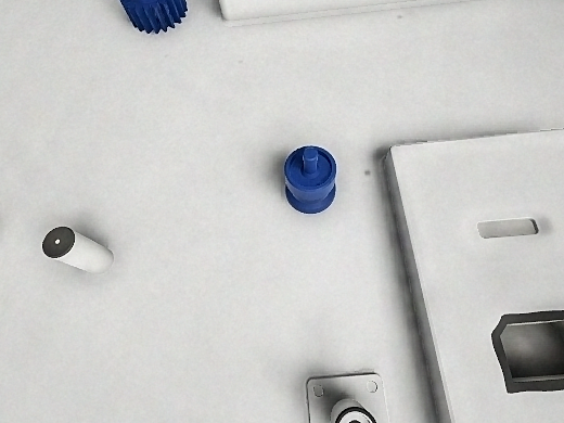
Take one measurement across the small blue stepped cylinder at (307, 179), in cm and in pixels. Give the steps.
Actual size ≈ 1.3 cm
Edges: (285, 179), (335, 179)
Size in the image = 335 - 285 = 50 px
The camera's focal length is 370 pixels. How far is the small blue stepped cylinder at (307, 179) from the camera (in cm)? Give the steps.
Distance from the camera = focal length * actual size / size in the image = 370 * 1.3 / 50 = 9.6 cm
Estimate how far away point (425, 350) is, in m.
0.087
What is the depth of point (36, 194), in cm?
11.4
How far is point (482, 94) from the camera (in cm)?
11.8
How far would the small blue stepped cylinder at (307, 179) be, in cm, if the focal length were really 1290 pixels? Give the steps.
Distance from the camera = focal length * actual size / size in the image = 1290 * 1.3 / 50 = 33.5 cm
